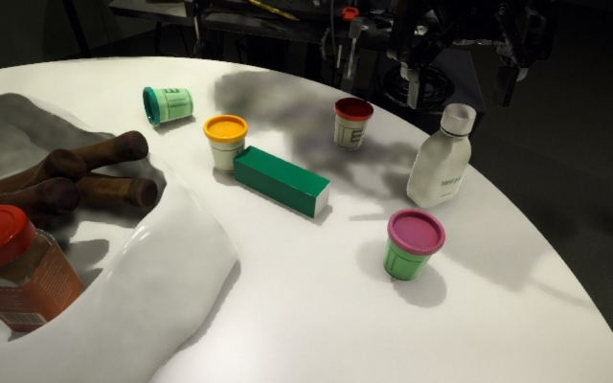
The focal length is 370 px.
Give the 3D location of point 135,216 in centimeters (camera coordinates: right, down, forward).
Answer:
(-17.6, 2.6, 37.9)

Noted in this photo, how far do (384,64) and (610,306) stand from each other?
1.076 meters

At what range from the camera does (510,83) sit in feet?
1.171

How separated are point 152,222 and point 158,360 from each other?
105 millimetres

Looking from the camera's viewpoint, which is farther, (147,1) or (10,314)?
(147,1)

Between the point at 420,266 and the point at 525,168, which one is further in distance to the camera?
the point at 525,168

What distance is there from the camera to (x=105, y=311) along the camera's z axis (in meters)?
0.252

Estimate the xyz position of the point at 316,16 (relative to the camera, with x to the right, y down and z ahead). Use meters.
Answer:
(0.018, -0.319, 0.672)

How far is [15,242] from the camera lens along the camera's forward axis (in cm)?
23.2

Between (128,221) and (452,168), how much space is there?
0.343 metres

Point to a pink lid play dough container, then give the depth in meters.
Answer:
(394, 265), 0.343 meters

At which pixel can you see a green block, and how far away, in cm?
[301,182], 39.9 cm

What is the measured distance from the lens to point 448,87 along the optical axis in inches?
36.92

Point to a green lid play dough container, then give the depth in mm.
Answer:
(167, 97), 494 mm

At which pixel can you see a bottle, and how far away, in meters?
(438, 181), 0.398 meters

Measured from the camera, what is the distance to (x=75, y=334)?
239mm

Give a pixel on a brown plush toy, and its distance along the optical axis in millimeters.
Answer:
(46, 202), 270 millimeters

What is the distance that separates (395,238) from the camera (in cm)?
31.8

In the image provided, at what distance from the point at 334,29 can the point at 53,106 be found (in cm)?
47.6

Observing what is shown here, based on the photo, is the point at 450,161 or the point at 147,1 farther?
the point at 147,1

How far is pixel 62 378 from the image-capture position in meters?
0.230

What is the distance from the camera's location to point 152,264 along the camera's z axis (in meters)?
0.280
